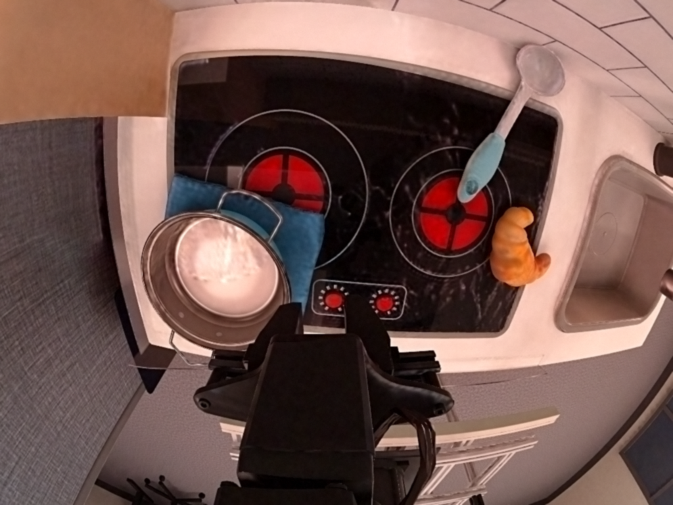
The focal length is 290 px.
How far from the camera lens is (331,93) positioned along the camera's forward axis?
0.512 ft

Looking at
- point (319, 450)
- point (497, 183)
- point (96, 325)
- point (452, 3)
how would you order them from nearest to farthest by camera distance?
point (319, 450) < point (452, 3) < point (497, 183) < point (96, 325)

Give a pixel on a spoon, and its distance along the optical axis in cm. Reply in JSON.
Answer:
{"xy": [548, 81], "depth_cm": 14.4}

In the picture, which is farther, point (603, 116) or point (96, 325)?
point (96, 325)

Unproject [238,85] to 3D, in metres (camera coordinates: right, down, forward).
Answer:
(-0.060, -0.102, 0.152)

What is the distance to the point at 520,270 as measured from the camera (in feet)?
0.560

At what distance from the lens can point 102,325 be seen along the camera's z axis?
246 millimetres

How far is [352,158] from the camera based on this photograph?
0.171 m

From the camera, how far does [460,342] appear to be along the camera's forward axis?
231 millimetres

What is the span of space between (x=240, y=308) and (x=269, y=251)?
2.65 inches

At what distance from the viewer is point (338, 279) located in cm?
20.2

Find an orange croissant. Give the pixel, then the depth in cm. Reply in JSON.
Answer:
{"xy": [509, 240], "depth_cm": 17.3}

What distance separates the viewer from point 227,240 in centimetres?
18.1

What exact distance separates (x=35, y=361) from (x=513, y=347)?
1.437ft

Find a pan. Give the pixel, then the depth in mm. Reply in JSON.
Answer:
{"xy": [204, 265], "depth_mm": 188}

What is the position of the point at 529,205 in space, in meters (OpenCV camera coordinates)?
(0.141, -0.034, 0.181)

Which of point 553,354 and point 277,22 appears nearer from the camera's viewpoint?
point 277,22

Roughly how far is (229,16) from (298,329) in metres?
0.194

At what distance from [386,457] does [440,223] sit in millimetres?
286

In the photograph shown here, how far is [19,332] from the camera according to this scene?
12.8 centimetres
